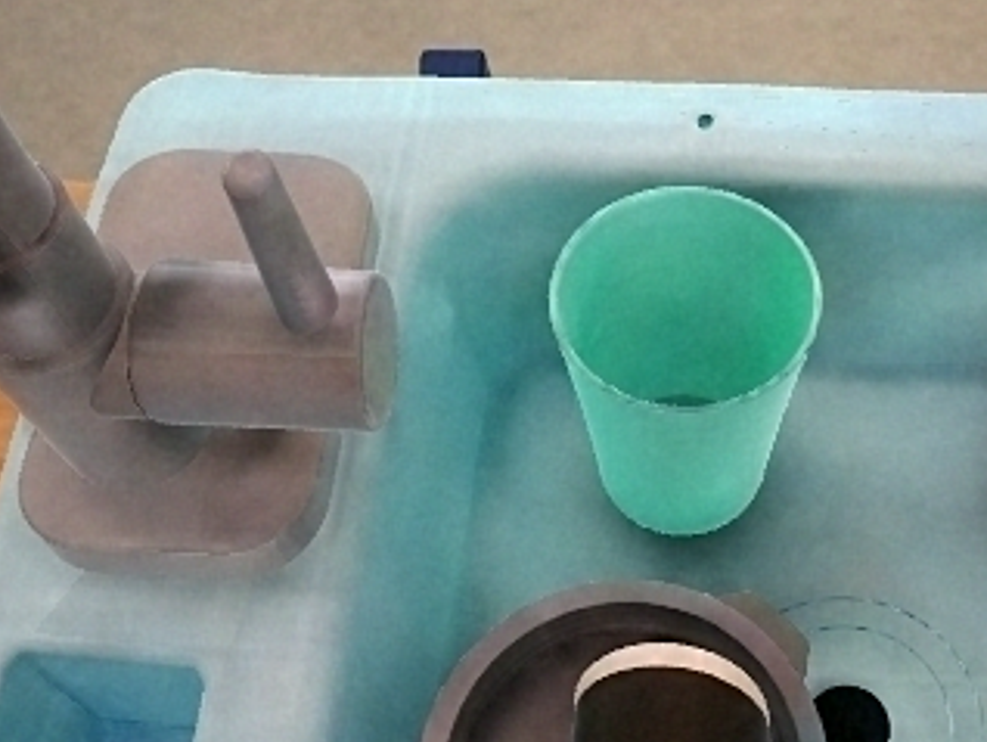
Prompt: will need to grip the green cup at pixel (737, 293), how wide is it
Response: 47 mm

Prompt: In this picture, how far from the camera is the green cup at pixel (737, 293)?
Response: 267 mm

